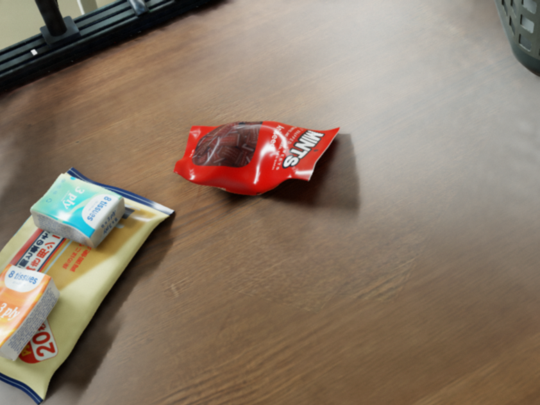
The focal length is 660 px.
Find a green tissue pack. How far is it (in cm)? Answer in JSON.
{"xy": [94, 216], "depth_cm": 59.6}
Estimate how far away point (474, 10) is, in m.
0.764
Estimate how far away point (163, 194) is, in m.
0.670
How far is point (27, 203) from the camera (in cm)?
70.0
